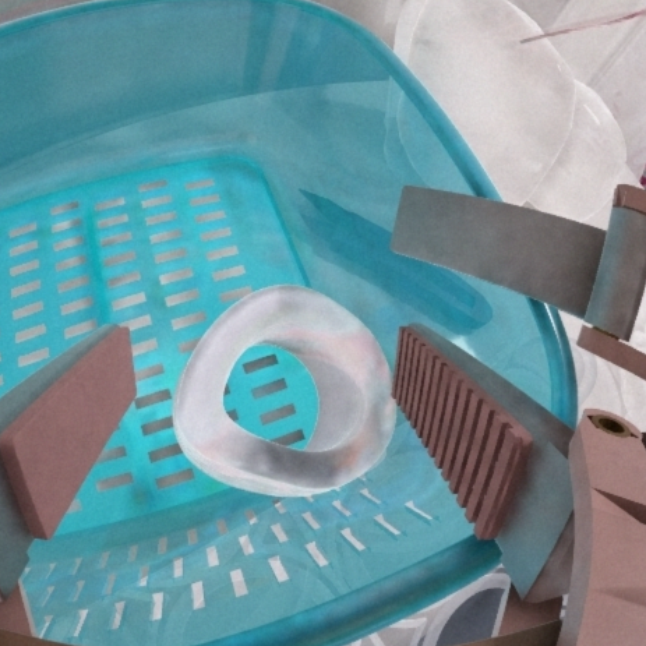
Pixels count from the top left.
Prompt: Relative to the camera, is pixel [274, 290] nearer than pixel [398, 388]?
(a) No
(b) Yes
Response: a

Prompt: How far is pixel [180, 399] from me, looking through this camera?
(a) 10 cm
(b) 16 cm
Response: a

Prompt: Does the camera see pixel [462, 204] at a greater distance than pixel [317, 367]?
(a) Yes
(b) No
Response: b

